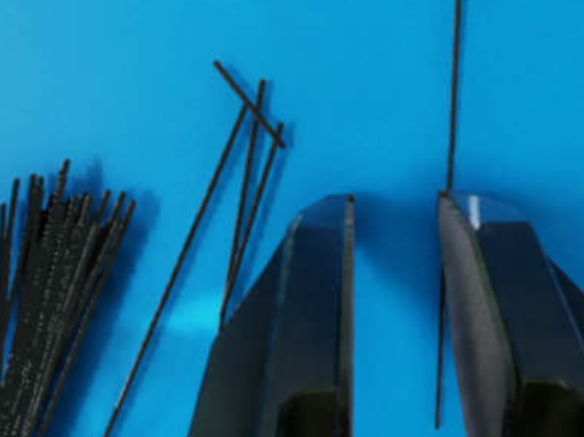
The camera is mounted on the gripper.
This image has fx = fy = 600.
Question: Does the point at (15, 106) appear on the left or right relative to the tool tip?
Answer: left

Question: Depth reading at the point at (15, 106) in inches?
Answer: approximately 4 inches

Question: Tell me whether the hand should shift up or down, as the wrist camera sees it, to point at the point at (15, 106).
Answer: up

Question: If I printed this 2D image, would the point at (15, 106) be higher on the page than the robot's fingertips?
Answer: yes

